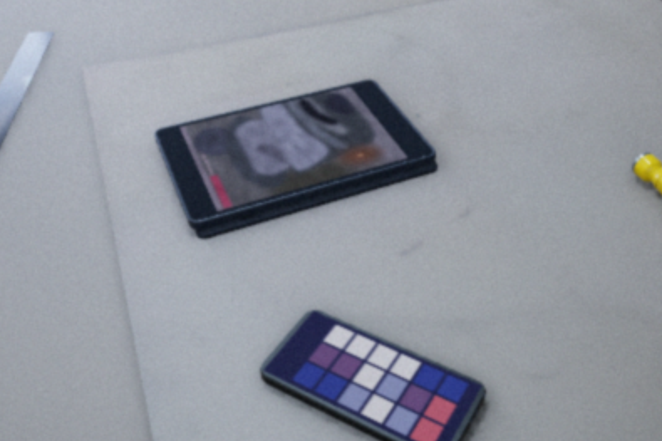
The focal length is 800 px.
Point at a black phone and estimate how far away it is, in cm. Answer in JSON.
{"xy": [364, 389], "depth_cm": 58.8}
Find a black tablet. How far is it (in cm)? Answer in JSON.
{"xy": [297, 138], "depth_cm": 83.9}
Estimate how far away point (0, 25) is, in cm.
107.2
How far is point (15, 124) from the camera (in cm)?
88.3
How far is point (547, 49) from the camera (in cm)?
103.6
